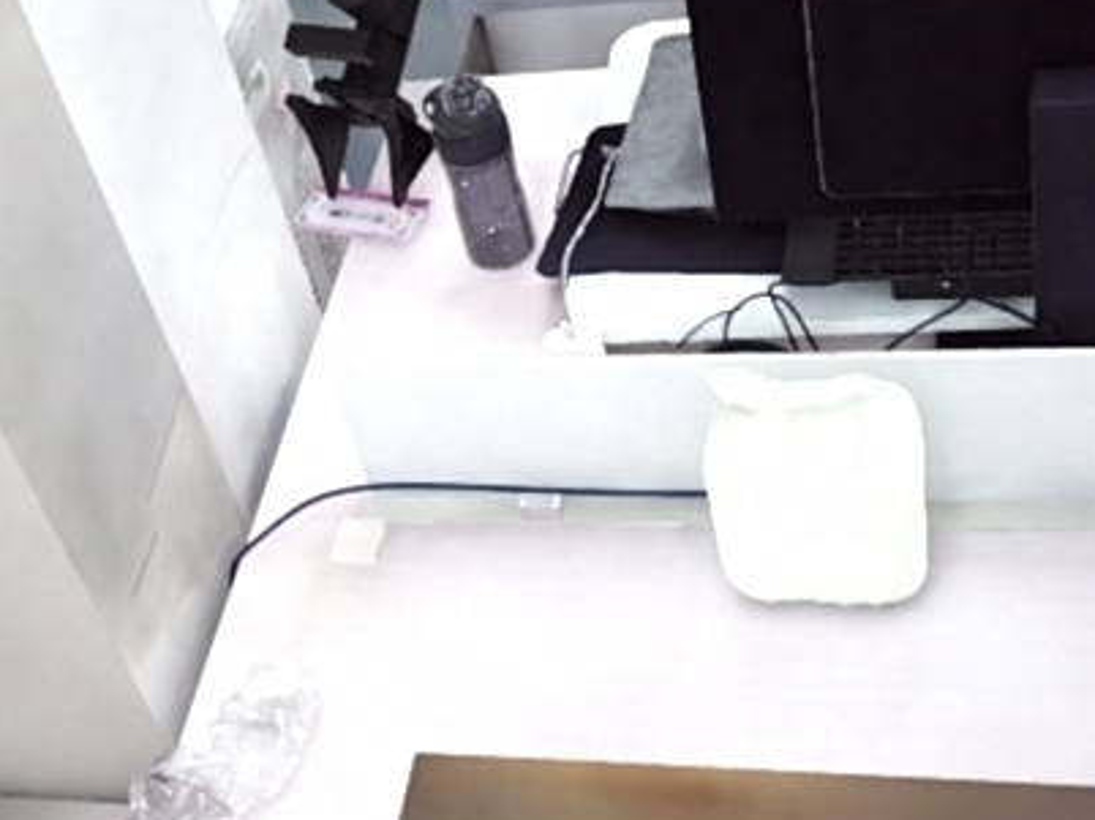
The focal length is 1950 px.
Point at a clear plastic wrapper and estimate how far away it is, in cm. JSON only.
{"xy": [251, 731], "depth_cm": 150.6}
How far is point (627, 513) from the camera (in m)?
1.602
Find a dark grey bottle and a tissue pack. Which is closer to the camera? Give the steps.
Dark grey bottle: pixel (486, 224), depth ≈ 181.8 cm
Tissue pack: pixel (799, 483), depth ≈ 139.0 cm
Comparison: 139.0 < 181.8
Answer: tissue pack
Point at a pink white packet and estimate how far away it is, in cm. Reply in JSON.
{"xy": [320, 211], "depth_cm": 198.6}
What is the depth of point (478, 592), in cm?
158.4
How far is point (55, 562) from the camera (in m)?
1.448
